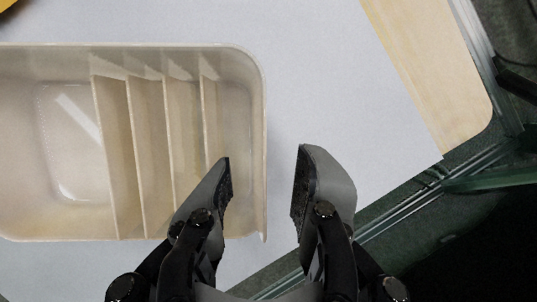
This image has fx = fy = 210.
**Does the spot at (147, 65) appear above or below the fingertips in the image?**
above

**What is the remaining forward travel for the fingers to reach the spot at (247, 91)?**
9.4 cm

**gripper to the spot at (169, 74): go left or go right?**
left

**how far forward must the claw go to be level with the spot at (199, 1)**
13.6 cm

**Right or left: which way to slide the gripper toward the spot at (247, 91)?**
left

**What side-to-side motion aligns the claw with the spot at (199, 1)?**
5.8 cm to the left

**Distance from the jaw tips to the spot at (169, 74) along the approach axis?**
7.4 cm

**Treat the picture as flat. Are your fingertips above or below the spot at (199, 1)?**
below

